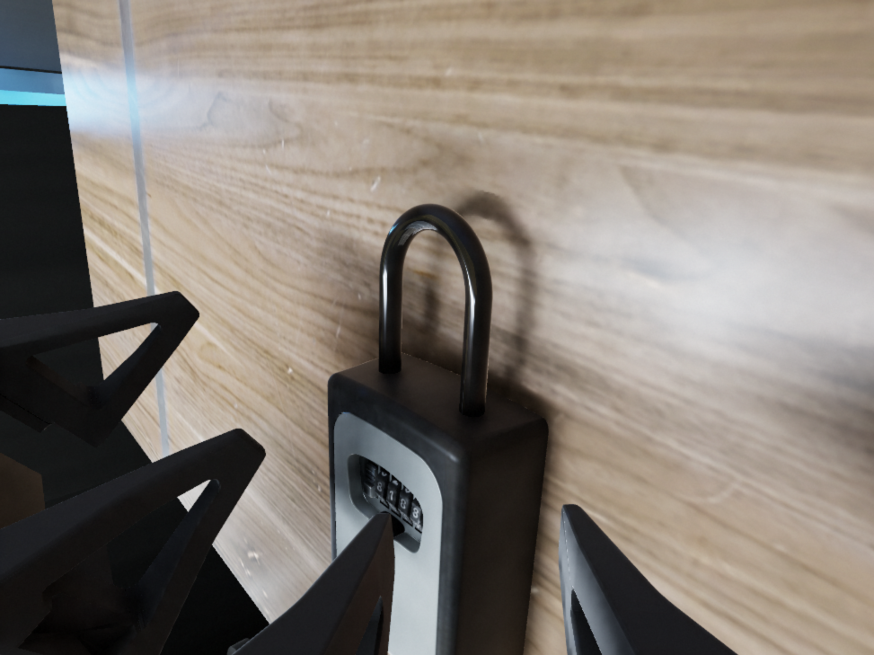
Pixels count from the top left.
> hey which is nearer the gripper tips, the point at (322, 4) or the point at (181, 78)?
Closer one's the point at (322, 4).
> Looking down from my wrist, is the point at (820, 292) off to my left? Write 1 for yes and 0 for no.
0
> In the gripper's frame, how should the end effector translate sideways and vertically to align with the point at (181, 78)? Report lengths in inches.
Shift 7.6 in left and 2.5 in up.
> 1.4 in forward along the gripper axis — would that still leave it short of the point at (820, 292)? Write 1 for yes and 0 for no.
1
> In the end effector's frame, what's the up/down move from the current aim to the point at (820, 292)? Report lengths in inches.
You need 1.2 in up.
